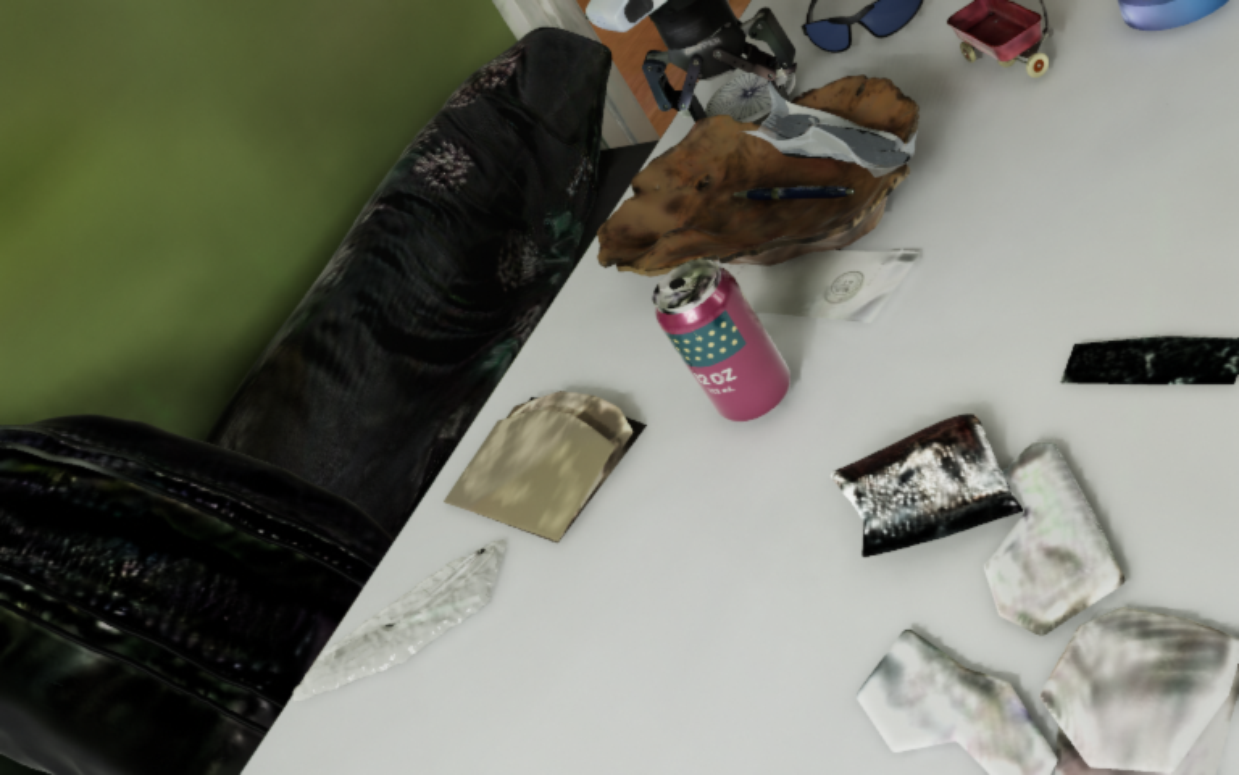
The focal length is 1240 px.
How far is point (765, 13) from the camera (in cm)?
121.1
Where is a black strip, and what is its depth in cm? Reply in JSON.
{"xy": [1146, 367], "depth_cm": 79.5}
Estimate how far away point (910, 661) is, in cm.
72.5
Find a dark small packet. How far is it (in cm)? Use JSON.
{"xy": [944, 494], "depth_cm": 78.3}
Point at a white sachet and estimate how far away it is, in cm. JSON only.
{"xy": [959, 696], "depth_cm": 69.3}
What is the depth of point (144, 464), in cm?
122.4
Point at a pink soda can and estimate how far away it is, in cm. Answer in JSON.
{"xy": [697, 330], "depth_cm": 89.8}
